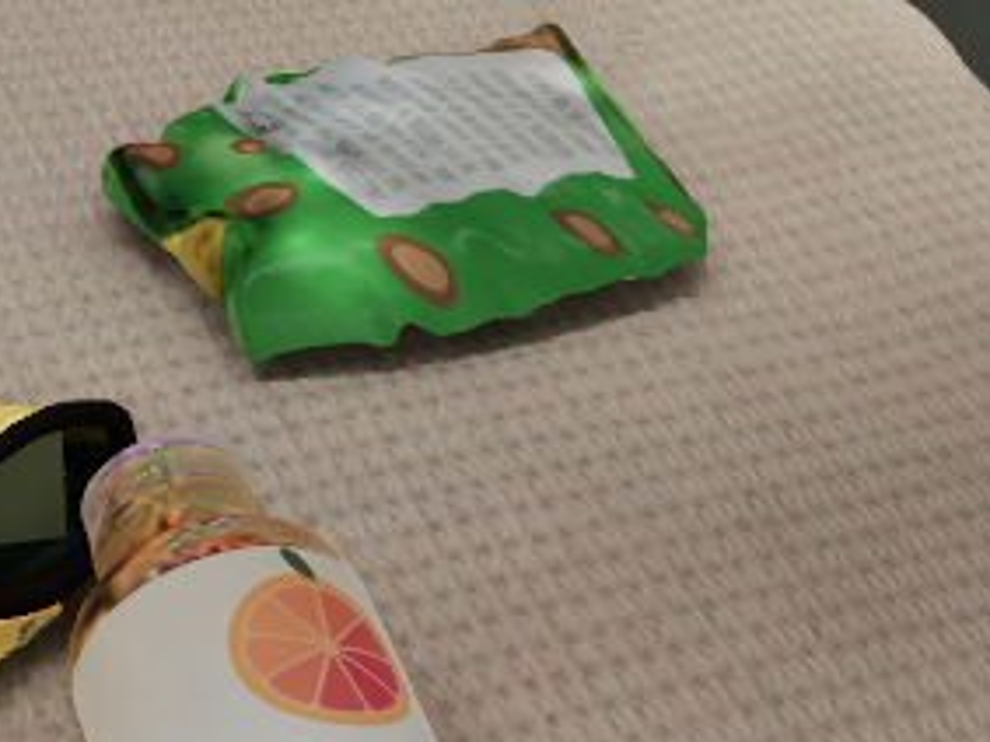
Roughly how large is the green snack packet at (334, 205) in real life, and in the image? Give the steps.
Physical size ≈ 15.7 cm
Endpoints: (153, 237), (654, 151)
Size in pixels = √((654 - 153)² + (237 - 151)²) = 508 px
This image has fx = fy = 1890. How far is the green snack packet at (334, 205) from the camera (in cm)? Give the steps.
Depth = focal length × physical size / size in pixels = 1890 × 15.7 / 508 = 58.4 cm
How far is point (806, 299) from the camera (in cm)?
58.3
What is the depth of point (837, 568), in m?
0.502
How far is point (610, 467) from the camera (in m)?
0.518
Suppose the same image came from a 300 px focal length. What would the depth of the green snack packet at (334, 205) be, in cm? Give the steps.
Depth = focal length × physical size / size in pixels = 300 × 15.7 / 508 = 9.3 cm
